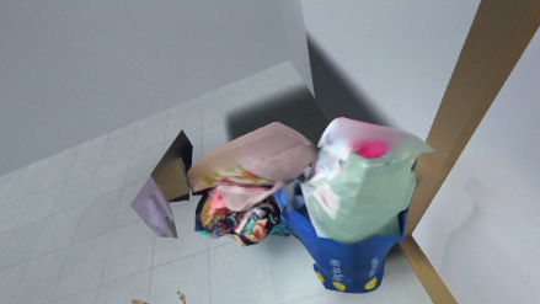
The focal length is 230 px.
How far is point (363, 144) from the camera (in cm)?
53.0
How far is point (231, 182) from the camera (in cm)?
86.1
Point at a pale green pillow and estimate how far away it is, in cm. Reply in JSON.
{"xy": [358, 164], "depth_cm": 55.1}
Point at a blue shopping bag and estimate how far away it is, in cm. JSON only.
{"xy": [359, 248], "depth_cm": 69.2}
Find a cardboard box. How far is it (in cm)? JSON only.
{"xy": [165, 175], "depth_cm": 155.1}
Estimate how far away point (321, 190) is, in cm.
64.1
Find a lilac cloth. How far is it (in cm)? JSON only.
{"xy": [153, 209], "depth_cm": 139.8}
